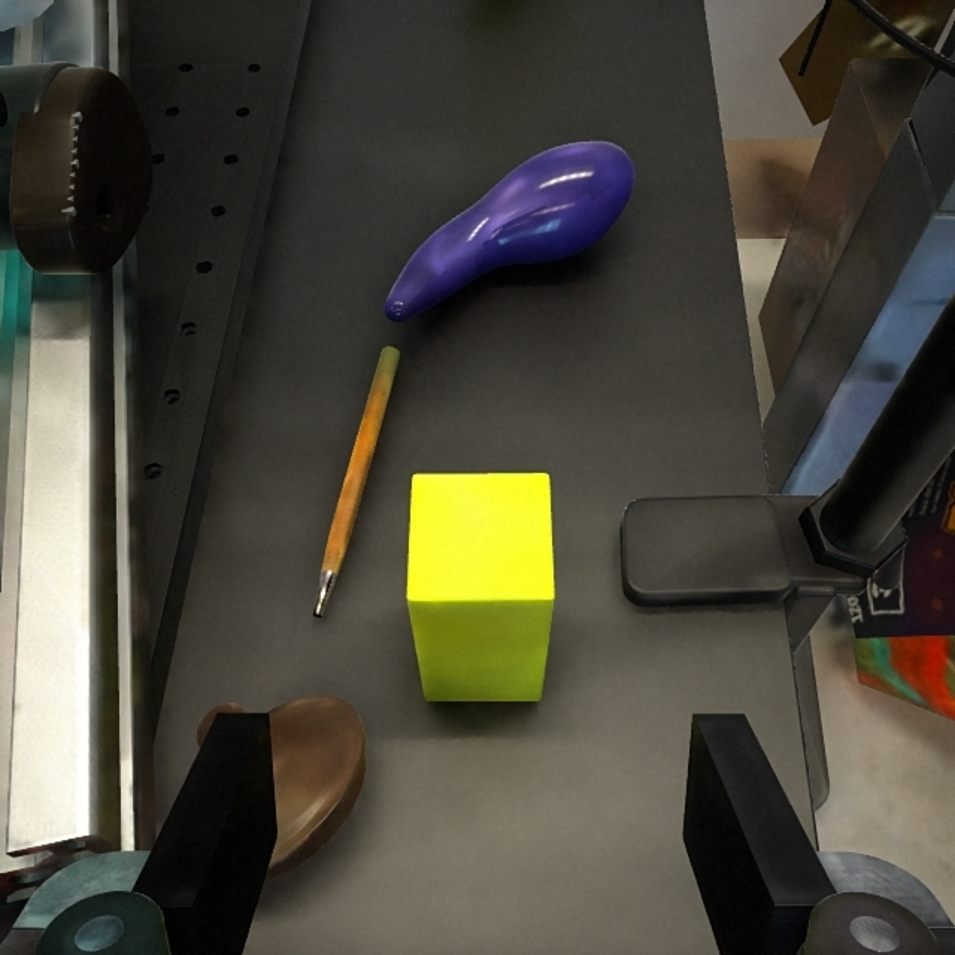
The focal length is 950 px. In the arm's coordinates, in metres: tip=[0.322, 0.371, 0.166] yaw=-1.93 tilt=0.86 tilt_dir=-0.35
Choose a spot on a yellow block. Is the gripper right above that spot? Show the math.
Yellow block: pixel (502, 609)
Spot straight below the gripper: (483, 862)
Gap right in the picture: about 0.004 m
Gap up in the picture: about 0.038 m
Picture right, in the arm's axes = (cos(yaw), sin(yaw)) = (cos(-1.93), sin(-1.93)) = (-0.352, -0.936)
Picture up, in the arm's axes = (-sin(yaw), cos(yaw)) = (0.936, -0.352)
Move = gap right * picture right + gap up * picture up = 0.004 * (-0.352, -0.936) + 0.038 * (0.936, -0.352) = (0.034, -0.017) m
New position = tip + move = (0.322, 0.371) + (0.034, -0.017) = (0.356, 0.354) m
Distance to move = sqrt(0.034^2 + (-0.017)^2) = 0.038 m
Lined up (within 0.02 m)? 0.038 >= 0.02, so no
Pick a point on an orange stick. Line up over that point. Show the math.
Orange stick: pixel (323, 594)
Spot straight below the gripper: (483, 862)
Gap right in the picture: about -0.042 m
Gap up in the picture: about 0.066 m
Picture right, in the arm's axes = (cos(yaw), sin(yaw)) = (cos(-1.93), sin(-1.93)) = (-0.352, -0.936)
Picture up, in the arm's axes = (-sin(yaw), cos(yaw)) = (0.936, -0.352)
Move = gap right * picture right + gap up * picture up = -0.042 * (-0.352, -0.936) + 0.066 * (0.936, -0.352) = (0.077, 0.016) m
New position = tip + move = (0.322, 0.371) + (0.077, 0.016) = (0.399, 0.387) m
Distance to move = sqrt(0.077^2 + 0.016^2) = 0.079 m
Lined up before moving (within 0.02 m)? 0.079 >= 0.02, so no
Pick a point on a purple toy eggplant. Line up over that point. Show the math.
Purple toy eggplant: pixel (584, 197)
Spot straight below the gripper: (483, 862)
Gap right in the picture: about 0.031 m
Gap up in the picture: about 0.187 m
Picture right, in the arm's axes = (cos(yaw), sin(yaw)) = (cos(-1.93), sin(-1.93)) = (-0.352, -0.936)
Picture up, in the arm's axes = (-sin(yaw), cos(yaw)) = (0.936, -0.352)
Move = gap right * picture right + gap up * picture up = 0.031 * (-0.352, -0.936) + 0.187 * (0.936, -0.352) = (0.164, -0.095) m
New position = tip + move = (0.322, 0.371) + (0.164, -0.095) = (0.486, 0.276) m
Distance to move = sqrt(0.164^2 + (-0.095)^2) = 0.190 m
Lined up before moving (within 0.02 m)? 0.190 >= 0.02, so no
